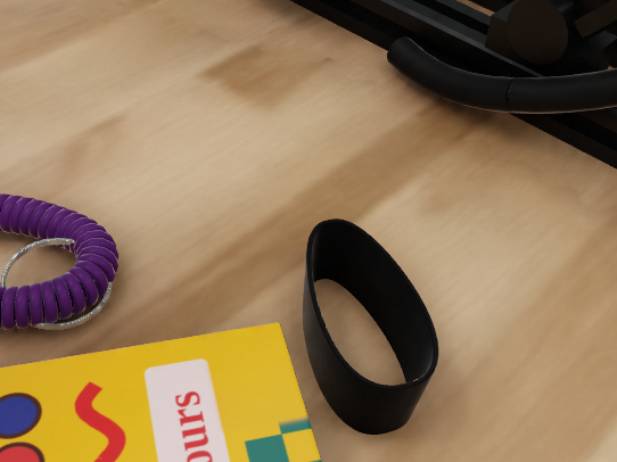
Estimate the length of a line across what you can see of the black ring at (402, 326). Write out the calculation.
Actual size ≈ 3.1 cm
Edges: (305, 343), (424, 303)
Apparent size = √((424 - 305)² + (343 - 303)²) = 126 px
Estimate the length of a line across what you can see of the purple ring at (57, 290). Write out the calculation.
Actual size ≈ 2.7 cm
Edges: (6, 261), (118, 261)
Apparent size = 118 - 6 = 112 px
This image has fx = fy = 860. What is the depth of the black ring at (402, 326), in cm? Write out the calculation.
Depth = focal length · actual size / apparent size = 860 · 3.1 / 126 = 21.2 cm
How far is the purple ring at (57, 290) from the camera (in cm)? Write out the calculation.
Depth = focal length · actual size / apparent size = 860 · 2.7 / 112 = 20.7 cm
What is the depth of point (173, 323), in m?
0.220
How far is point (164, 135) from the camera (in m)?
0.272
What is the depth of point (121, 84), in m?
0.289
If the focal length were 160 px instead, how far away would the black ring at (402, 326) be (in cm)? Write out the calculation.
Depth = focal length · actual size / apparent size = 160 · 3.1 / 126 = 3.9 cm
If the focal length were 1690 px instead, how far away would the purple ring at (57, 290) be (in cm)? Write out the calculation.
Depth = focal length · actual size / apparent size = 1690 · 2.7 / 112 = 40.7 cm
